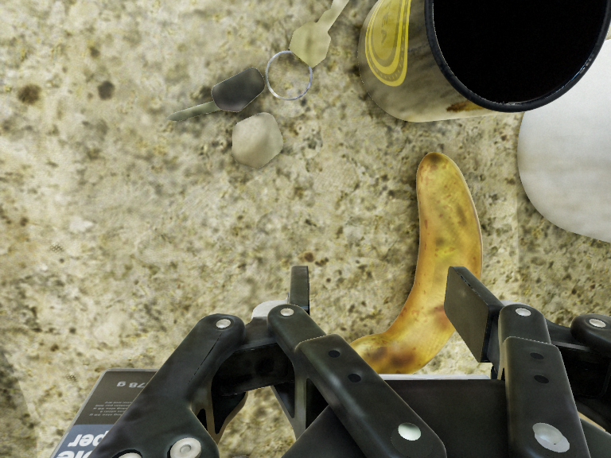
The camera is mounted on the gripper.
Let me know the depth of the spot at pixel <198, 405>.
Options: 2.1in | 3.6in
3.6in
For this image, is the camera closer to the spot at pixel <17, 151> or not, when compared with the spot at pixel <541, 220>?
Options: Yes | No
Yes
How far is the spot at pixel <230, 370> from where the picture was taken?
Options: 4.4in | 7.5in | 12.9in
4.4in
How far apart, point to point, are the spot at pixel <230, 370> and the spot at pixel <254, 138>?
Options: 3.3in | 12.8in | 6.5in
6.5in
